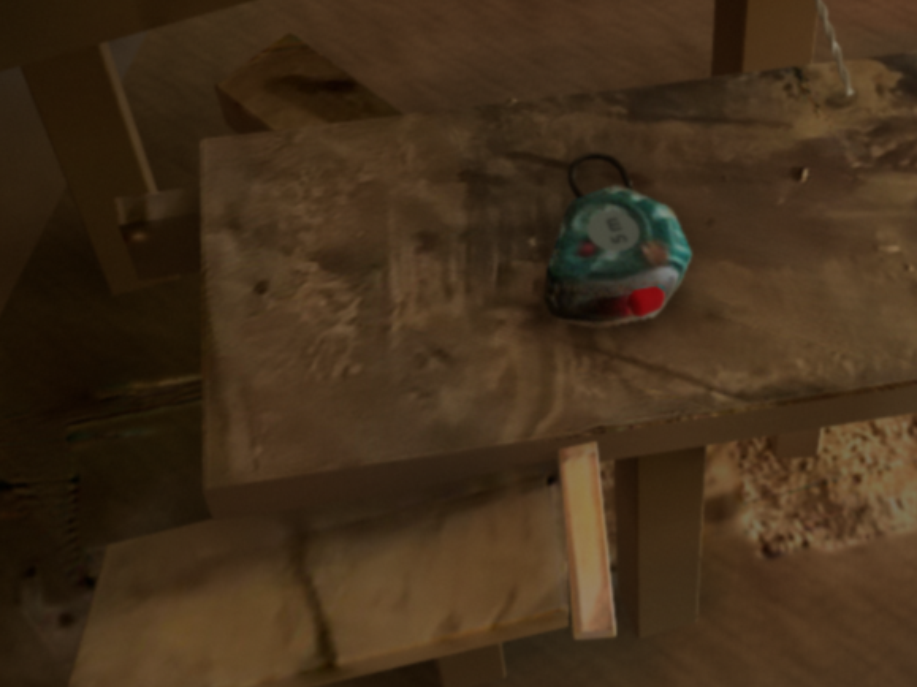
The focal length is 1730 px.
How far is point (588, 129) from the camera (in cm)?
106.6
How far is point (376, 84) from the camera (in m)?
1.918
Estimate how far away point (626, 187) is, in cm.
100.1
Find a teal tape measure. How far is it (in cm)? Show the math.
Location: (616, 250)
Edges: (559, 232), (688, 261)
Size in pixels = sqrt((688 - 559)**2 + (261 - 232)**2) = 132 px
True size ~ 7.3 cm
Depth = focal length * true size / size in pixels = 1730 * 7.3 / 132 = 95.7 cm
